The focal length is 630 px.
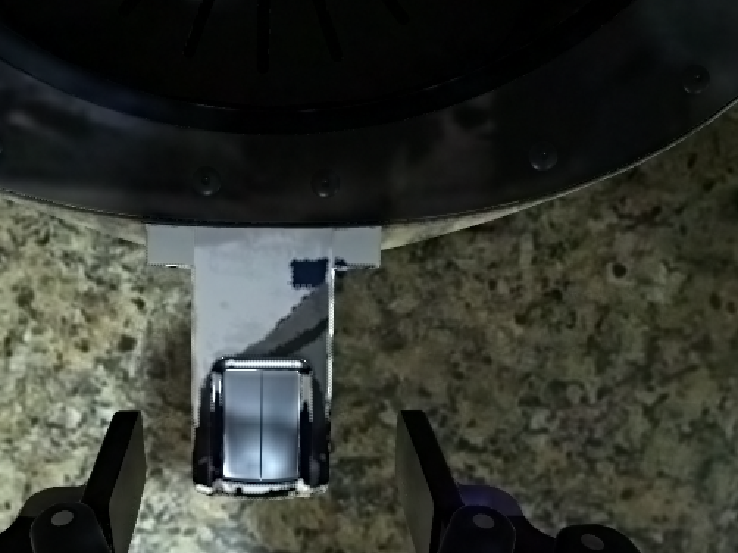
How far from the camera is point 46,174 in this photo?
0.118 metres

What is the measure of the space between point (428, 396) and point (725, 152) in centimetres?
17.3

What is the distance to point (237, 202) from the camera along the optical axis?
12.5 centimetres

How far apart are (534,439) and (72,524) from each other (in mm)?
219

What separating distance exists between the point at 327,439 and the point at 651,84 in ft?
0.325

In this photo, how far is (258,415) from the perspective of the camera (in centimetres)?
13.2

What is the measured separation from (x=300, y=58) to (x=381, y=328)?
122 millimetres

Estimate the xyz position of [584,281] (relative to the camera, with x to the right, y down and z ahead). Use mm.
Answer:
(91, 3, 299)

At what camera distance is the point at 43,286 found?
256mm

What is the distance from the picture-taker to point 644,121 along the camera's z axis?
141 millimetres

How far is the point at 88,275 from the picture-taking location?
0.852 feet

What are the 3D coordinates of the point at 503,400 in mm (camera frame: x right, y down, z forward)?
(55, 55, 288)

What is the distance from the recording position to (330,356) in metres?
0.133

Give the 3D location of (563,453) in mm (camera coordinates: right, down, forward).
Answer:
(81, 77, 291)

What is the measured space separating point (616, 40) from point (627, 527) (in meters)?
0.227

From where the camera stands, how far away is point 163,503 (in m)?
0.258

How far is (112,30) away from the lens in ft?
0.655

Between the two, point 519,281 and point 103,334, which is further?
point 519,281

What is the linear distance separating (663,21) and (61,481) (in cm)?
26.0
